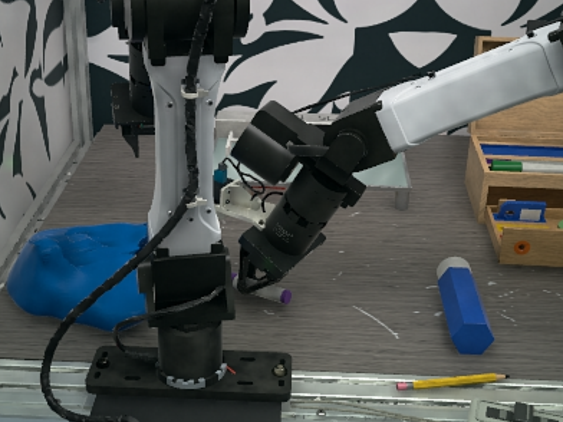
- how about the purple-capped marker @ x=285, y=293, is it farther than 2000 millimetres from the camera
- no
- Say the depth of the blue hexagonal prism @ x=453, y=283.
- 990 millimetres
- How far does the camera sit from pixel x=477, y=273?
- 1094 millimetres
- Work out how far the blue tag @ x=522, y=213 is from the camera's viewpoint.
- 1174 millimetres
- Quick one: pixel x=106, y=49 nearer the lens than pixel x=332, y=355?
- no
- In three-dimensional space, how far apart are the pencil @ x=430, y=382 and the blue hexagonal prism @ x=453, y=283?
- 154 millimetres
